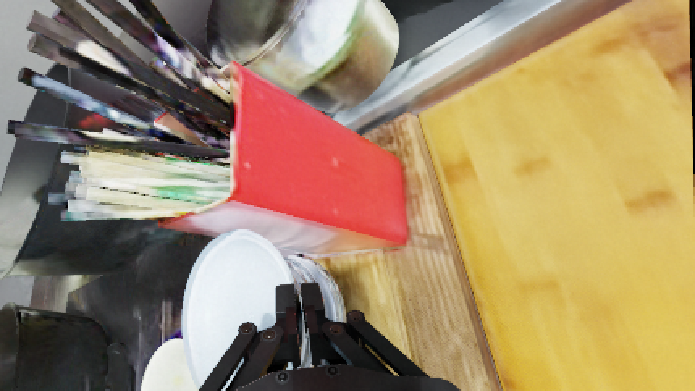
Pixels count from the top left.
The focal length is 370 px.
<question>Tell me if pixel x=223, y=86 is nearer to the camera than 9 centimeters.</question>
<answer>No</answer>
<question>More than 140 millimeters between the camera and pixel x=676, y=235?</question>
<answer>Yes</answer>
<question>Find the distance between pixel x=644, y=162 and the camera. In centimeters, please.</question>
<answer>Pixel x=644, y=162 sits about 23.9 centimeters away.</answer>
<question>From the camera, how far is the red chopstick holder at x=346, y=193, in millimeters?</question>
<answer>Approximately 227 millimeters.</answer>
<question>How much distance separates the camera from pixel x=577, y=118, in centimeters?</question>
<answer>I'd say 26.1 centimeters.</answer>
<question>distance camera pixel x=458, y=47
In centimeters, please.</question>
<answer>Roughly 28.7 centimeters from the viewpoint.</answer>
